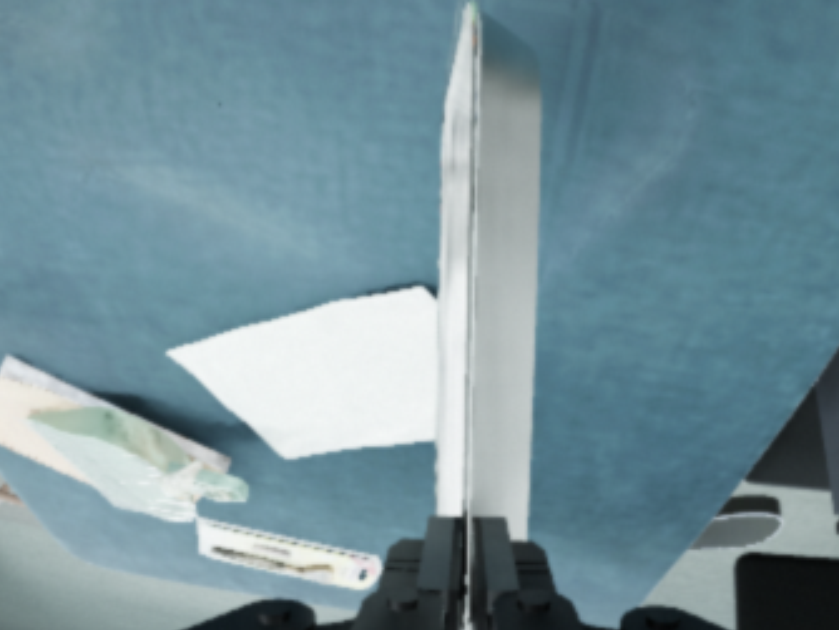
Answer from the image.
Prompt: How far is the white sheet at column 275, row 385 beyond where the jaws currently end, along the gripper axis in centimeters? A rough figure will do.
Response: 39 centimetres.

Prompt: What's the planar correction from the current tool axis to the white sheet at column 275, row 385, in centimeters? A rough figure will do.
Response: Left: 14 centimetres, down: 4 centimetres.

